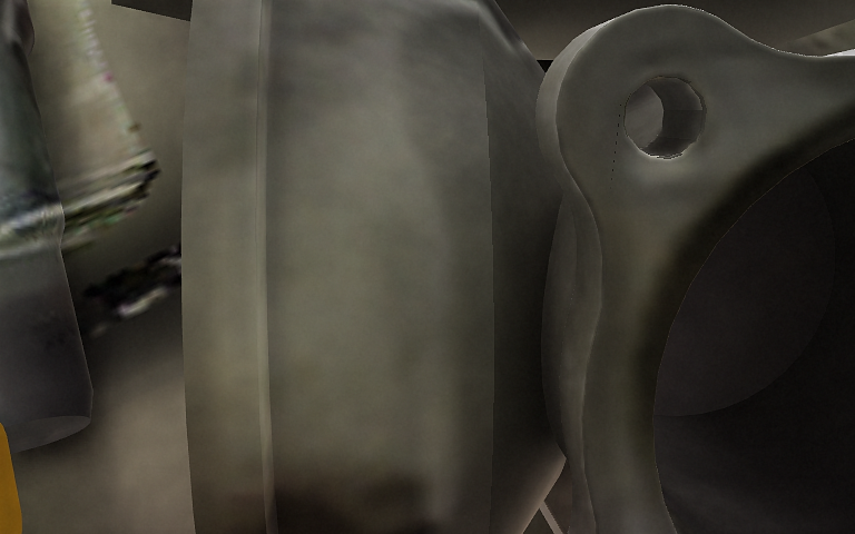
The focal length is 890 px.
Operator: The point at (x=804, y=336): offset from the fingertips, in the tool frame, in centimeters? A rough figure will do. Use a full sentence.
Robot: It's 7 cm right, 3 cm down and 8 cm forward in the gripper's frame.
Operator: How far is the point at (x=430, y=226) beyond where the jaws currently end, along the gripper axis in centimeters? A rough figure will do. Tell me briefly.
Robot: I'd say 3 cm.
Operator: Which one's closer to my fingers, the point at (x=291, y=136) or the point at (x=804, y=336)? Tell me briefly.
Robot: The point at (x=291, y=136) is closer.
